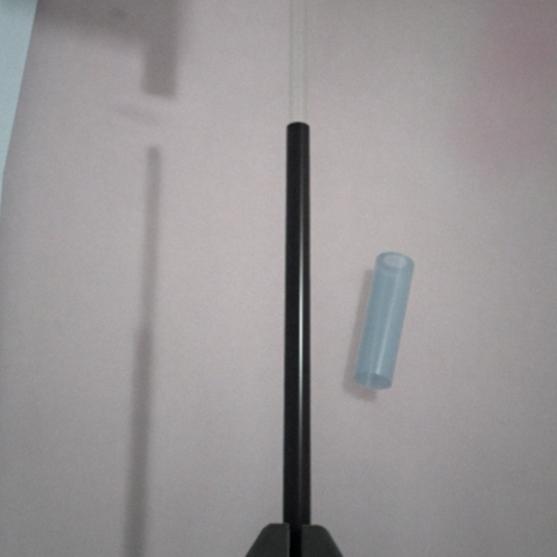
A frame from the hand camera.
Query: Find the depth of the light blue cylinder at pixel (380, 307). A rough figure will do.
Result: The camera is 19 centimeters from the light blue cylinder at pixel (380, 307).
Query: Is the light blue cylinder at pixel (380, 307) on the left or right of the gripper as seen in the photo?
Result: Pretty sure it's right.
